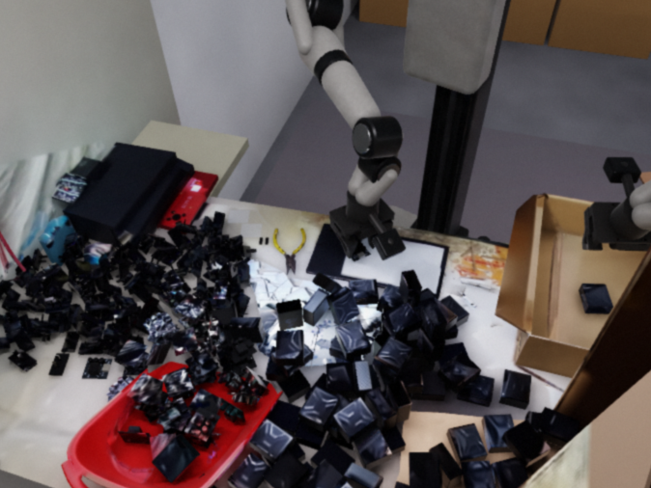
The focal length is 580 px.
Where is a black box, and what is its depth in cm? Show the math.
Location: (119, 179)
Edges: (88, 239), (149, 147)
Size in pixels = √((149 - 88)² + (239 - 147)²) = 110 px
True size ≈ 23.5 cm
Depth = focal length × true size / size in pixels = 580 × 23.5 / 110 = 123.9 cm
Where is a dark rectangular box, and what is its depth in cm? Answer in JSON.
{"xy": [318, 300], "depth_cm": 99.7}
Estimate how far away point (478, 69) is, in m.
1.123
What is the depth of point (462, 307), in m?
1.014
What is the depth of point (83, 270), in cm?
107.2
